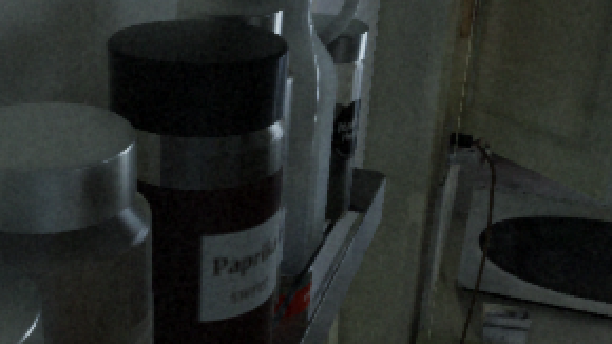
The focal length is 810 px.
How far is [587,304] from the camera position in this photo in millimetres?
1790

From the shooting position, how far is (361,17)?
116.0 cm

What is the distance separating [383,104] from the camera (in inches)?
55.33

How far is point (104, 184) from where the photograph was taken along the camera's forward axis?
0.550 feet

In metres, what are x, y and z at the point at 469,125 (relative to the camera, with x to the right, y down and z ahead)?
(0.335, -0.097, 1.752)

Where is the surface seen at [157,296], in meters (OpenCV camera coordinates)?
(-0.043, 0.036, 0.231)

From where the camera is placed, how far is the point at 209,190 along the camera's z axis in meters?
0.218

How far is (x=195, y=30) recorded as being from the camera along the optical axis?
236 mm

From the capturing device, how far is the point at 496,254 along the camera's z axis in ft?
5.909

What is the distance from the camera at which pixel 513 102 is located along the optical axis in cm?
164.5

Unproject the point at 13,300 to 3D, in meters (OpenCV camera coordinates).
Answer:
(-0.055, 0.024, 0.145)

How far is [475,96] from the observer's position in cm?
172.8
